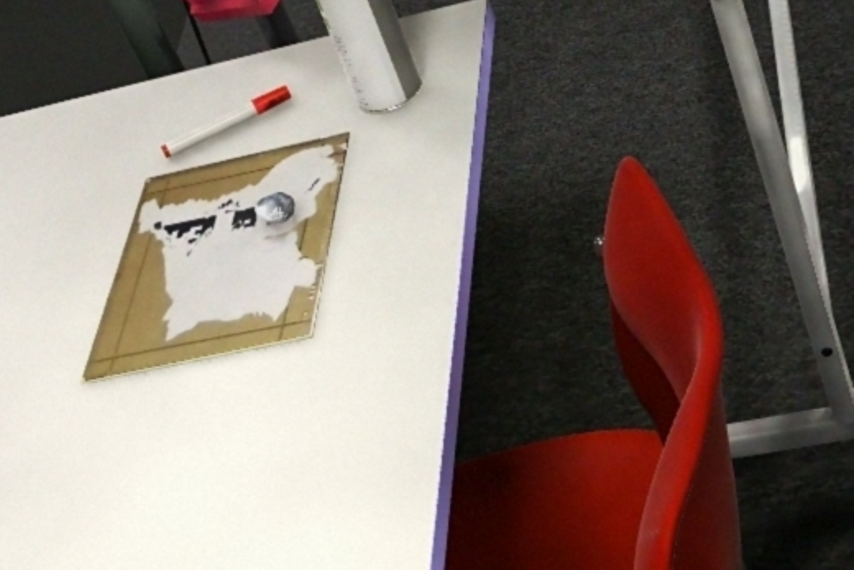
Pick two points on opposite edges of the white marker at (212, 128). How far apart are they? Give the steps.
Physical size ~ 9.8 cm
Opposite edges: (163, 152), (254, 108)
Size in the image = sqrt((254 - 163)**2 + (152 - 108)**2) = 101 px
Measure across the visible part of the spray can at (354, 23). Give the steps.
Physical size ~ 6.3 cm
Opposite edges: (330, 33), (394, 7)
Size in the image = sqrt((394 - 330)**2 + (33 - 7)**2) = 69 px
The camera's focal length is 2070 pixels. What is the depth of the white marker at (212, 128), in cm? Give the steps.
Distance from the camera = focal length * physical size / size in the image = 2070 * 9.8 / 101 = 200.9 cm
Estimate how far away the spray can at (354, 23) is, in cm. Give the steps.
Distance from the camera = focal length * physical size / size in the image = 2070 * 6.3 / 69 = 189.0 cm
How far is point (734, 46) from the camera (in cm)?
202.3
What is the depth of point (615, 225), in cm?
168.9
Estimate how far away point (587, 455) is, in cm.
189.4
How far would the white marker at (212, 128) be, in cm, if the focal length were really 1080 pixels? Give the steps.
Distance from the camera = focal length * physical size / size in the image = 1080 * 9.8 / 101 = 104.8 cm
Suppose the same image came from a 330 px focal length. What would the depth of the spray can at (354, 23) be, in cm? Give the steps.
Distance from the camera = focal length * physical size / size in the image = 330 * 6.3 / 69 = 30.1 cm
